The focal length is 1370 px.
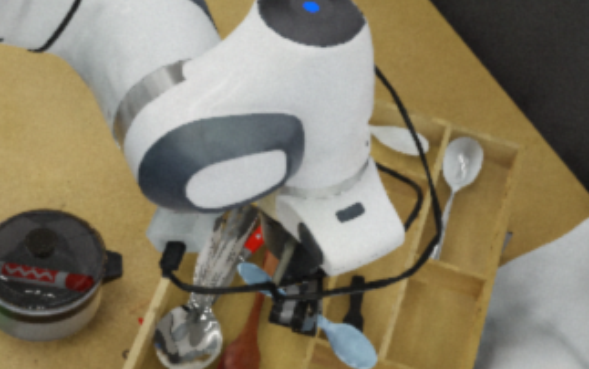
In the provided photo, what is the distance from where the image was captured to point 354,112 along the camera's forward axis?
91.6 centimetres

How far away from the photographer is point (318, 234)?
95.7 centimetres

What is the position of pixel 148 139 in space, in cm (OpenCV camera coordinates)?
(-9.2, -2.8, 87.8)

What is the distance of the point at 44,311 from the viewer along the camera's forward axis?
4.623 feet

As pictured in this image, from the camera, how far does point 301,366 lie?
1.230 m

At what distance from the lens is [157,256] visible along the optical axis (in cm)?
147.5

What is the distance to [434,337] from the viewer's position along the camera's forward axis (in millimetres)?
1313

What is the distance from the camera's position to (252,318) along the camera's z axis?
1286 millimetres

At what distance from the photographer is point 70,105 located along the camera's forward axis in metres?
1.588

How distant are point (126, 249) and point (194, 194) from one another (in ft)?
1.957

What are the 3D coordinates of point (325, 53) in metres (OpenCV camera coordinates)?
(0.020, -0.082, 0.871)
